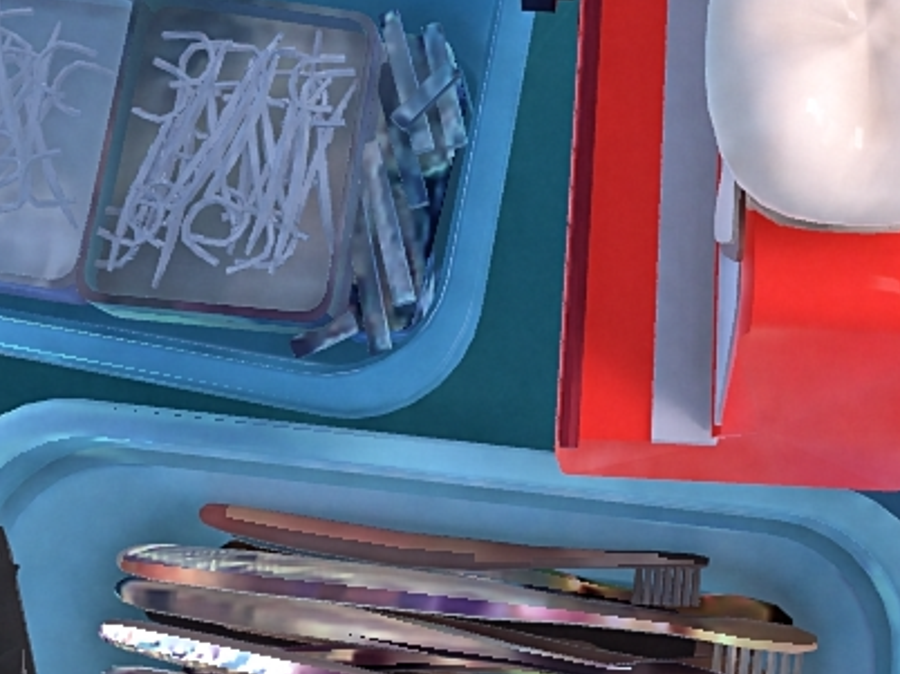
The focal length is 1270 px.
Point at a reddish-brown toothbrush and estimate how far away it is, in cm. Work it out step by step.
Pixel: (276, 531)
Edges: (222, 531), (700, 582)
Span in pixels = sqrt((700 - 222)**2 + (582 - 531)**2) = 481 px
Actual span ~ 12.8 cm
Depth = focal length * actual span / span in pixels = 1270 * 12.8 / 481 = 33.8 cm
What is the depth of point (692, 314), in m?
0.120
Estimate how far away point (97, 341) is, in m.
0.299
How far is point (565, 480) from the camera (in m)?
0.285
